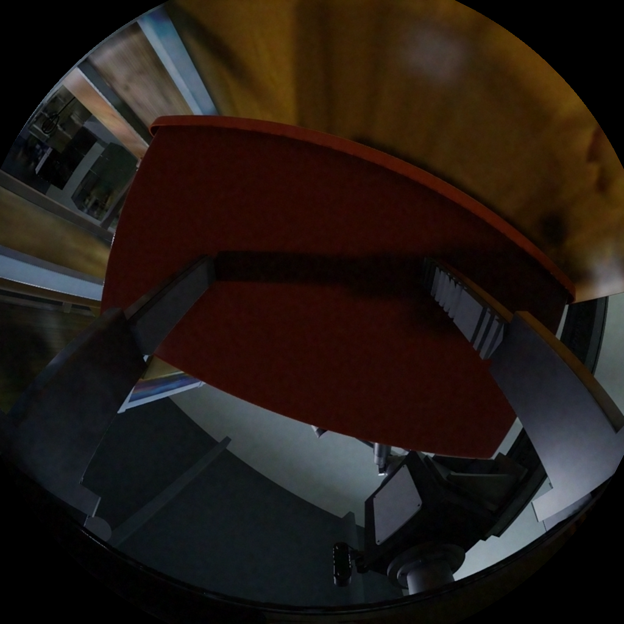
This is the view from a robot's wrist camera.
Find the distance between the spot at (311, 162) and the spot at (142, 220).
[A] 0.095 m [B] 0.043 m [C] 0.009 m [D] 0.020 m
A
Distance, the spot at (278, 78) to the spot at (315, 293)?
[A] 0.232 m [B] 0.106 m
A
Work out how far the spot at (278, 78) is from the camera's viewpoint.
[A] 0.151 m [B] 0.259 m
A
